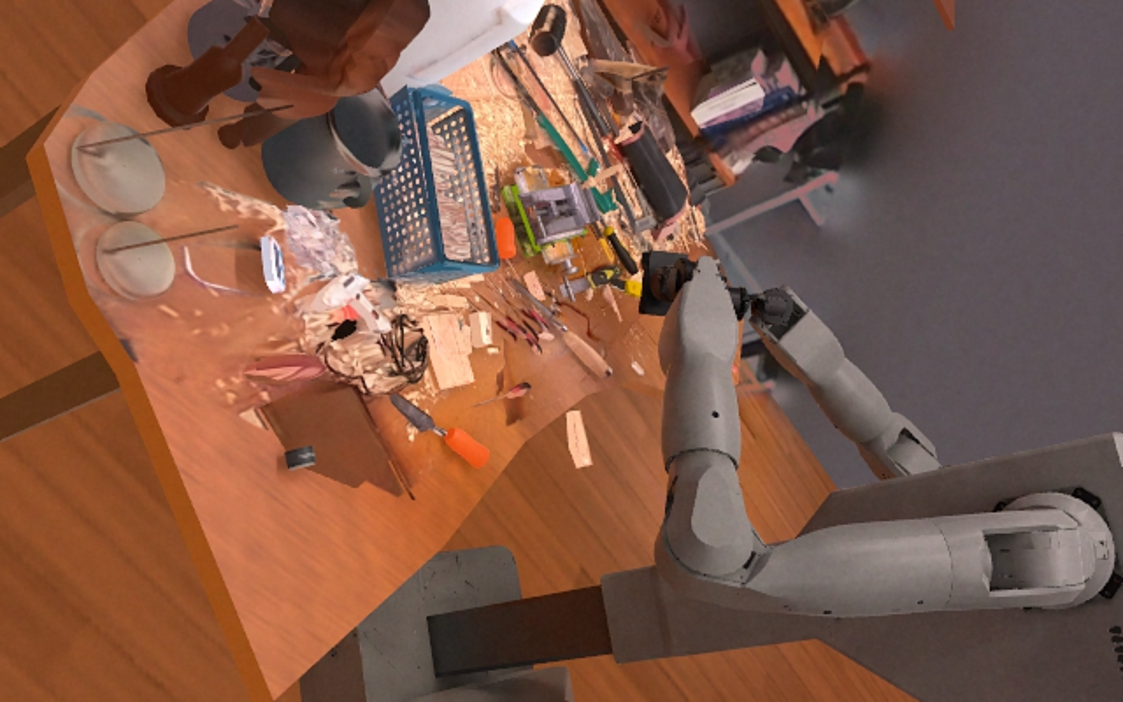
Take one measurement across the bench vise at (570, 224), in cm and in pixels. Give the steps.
Actual span ~ 15.1 cm
Edges: (519, 243), (599, 214)
Span in pixels = sqrt((599 - 519)**2 + (243 - 214)**2) = 85 px
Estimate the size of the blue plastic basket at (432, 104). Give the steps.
Actual span ~ 29.2 cm
Edges: (411, 87), (446, 282)
Span in pixels = sqrt((446 - 411)**2 + (282 - 87)**2) = 198 px
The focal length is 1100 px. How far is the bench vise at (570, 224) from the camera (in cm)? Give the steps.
Distance = focal length * actual span / span in pixels = 1100 * 15.1 / 85 = 195.4 cm
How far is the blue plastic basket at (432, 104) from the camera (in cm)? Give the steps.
Distance = focal length * actual span / span in pixels = 1100 * 29.2 / 198 = 162.2 cm
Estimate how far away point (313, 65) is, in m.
1.31
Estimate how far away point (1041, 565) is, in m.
1.35
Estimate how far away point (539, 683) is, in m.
2.21
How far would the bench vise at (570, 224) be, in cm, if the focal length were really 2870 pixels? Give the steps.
Distance = focal length * actual span / span in pixels = 2870 * 15.1 / 85 = 509.8 cm
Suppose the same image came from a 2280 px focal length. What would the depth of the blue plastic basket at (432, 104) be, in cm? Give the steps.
Distance = focal length * actual span / span in pixels = 2280 * 29.2 / 198 = 336.2 cm
